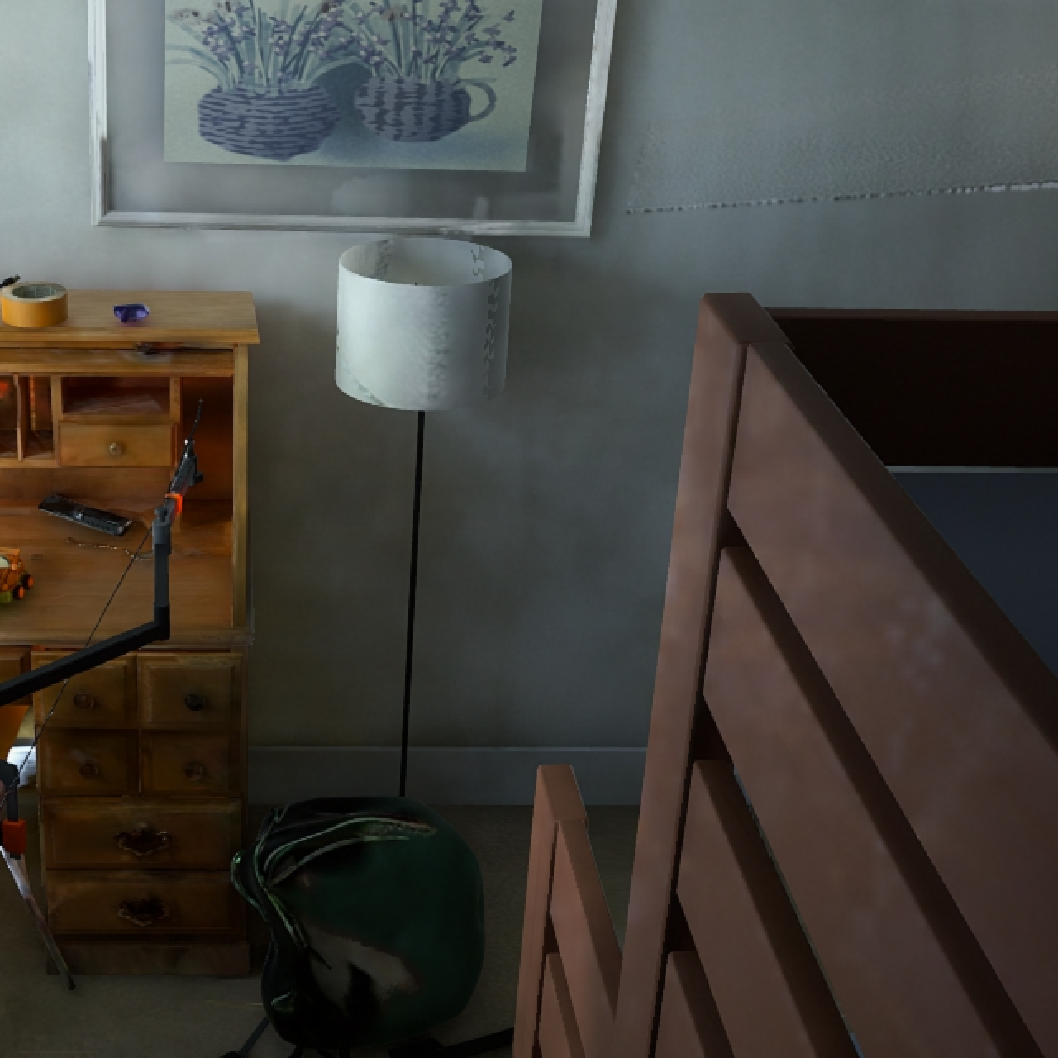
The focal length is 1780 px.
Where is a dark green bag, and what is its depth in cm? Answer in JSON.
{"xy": [344, 890], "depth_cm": 300.8}
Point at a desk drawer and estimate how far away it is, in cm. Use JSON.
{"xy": [162, 850], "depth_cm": 317.6}
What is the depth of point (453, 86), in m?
3.169
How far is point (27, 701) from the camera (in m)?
3.041
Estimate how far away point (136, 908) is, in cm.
322.4
